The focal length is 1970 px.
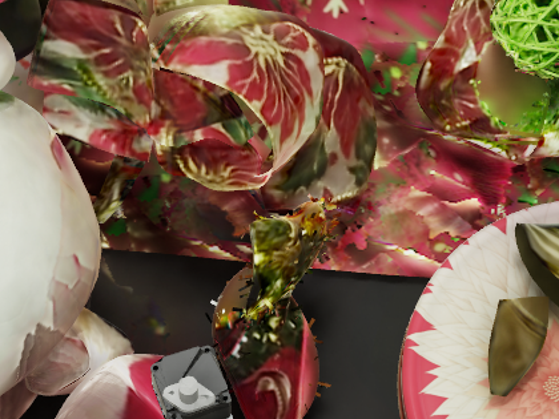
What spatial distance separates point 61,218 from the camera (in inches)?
32.42

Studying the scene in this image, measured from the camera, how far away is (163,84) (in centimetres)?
87.0

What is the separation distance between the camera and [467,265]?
798 mm

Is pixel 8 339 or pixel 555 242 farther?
pixel 8 339

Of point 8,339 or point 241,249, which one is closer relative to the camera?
point 8,339

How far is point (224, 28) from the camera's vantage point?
864mm

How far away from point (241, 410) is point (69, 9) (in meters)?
0.211

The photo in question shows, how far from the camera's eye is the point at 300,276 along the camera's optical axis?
88.0cm

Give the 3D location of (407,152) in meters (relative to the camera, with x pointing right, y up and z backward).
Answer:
(0.065, 0.029, -0.998)

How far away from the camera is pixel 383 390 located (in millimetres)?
953

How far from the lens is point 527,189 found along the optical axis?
0.995 metres

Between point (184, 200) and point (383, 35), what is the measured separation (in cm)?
14.2

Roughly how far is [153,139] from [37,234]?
0.083 meters

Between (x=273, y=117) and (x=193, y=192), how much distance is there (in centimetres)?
16.3

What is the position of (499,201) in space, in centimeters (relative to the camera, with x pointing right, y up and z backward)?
(11.1, 0.4, -99.1)

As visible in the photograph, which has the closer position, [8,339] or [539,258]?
[539,258]

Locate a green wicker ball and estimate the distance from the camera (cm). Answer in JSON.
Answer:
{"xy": [531, 1], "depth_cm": 90.6}

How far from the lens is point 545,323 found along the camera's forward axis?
0.772m
